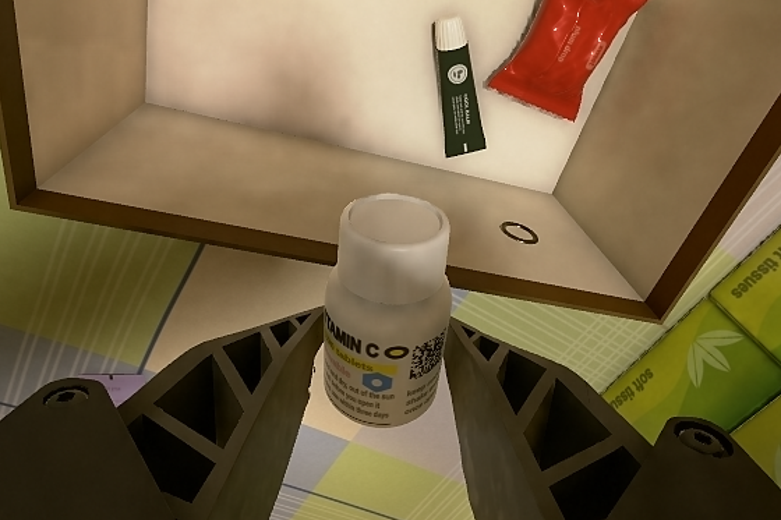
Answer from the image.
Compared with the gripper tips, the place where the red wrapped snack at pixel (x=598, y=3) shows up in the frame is higher.
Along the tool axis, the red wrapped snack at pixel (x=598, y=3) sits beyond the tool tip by 142 millimetres.
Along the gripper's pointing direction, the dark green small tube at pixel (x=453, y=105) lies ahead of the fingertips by 155 millimetres.
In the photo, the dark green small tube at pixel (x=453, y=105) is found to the right of the gripper.
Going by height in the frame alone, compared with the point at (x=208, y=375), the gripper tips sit higher.
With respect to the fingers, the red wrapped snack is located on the right.
